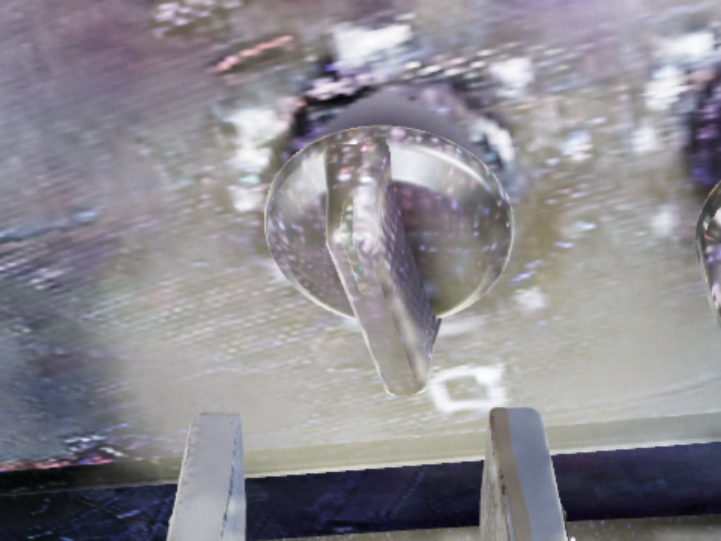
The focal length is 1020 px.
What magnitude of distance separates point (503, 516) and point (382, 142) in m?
0.066

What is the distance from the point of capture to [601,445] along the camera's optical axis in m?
0.228

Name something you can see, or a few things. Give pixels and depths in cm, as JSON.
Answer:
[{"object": "burner knob", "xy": [347, 212], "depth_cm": 15.4}]

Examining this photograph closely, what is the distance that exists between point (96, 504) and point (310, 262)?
8.63 inches

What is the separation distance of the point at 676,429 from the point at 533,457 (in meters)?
0.102

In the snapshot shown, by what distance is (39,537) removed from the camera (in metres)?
0.387

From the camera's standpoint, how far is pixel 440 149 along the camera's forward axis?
164mm

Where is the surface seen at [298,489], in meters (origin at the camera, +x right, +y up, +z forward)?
(-0.021, -0.073, 0.343)

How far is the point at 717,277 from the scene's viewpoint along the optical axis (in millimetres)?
159

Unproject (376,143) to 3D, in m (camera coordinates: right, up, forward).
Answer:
(0.003, 0.020, 0.163)

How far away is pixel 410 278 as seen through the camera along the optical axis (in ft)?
0.564

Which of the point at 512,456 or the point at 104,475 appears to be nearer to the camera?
the point at 512,456

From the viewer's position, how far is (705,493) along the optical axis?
1.070ft

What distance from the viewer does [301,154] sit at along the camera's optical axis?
0.555 ft

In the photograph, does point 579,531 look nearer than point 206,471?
No

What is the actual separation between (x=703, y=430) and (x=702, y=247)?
7.2 centimetres

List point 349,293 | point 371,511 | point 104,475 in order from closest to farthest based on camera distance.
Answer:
1. point 349,293
2. point 104,475
3. point 371,511

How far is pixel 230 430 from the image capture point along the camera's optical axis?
0.138 metres
